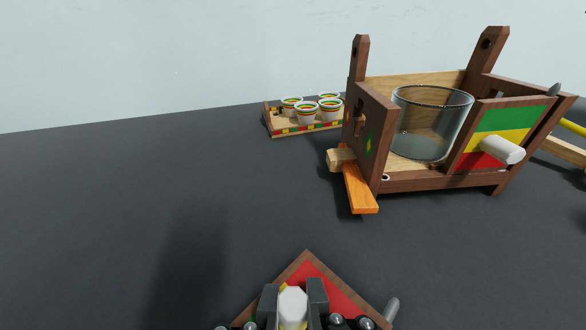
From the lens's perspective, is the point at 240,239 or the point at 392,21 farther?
the point at 392,21

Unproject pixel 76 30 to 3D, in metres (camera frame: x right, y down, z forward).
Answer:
(-0.371, -0.231, 0.338)

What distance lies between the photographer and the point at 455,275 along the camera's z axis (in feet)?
0.46

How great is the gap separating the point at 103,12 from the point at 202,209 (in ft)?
1.32

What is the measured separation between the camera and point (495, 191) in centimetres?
19.1

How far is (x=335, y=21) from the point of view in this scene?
1.374ft

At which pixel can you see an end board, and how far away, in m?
[367, 145], 0.172 m

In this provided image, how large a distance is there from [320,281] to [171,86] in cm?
47.6

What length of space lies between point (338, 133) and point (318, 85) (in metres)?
0.23

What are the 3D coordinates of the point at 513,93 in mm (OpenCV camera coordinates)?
(188, -61, 169)

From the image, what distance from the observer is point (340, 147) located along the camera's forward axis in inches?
8.99

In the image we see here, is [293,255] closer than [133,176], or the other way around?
[293,255]

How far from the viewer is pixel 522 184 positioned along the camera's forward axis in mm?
207

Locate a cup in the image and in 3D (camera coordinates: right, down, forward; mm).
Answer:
(332,108), at (64, -90, 316)

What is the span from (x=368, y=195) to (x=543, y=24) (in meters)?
0.82

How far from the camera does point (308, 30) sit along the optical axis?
16.39 inches

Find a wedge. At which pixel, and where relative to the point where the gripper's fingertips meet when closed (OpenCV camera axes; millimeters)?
[364, 195], offset (61, -39, 69)

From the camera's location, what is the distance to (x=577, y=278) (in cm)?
13.4

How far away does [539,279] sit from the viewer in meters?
0.14

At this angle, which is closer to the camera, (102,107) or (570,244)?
(570,244)
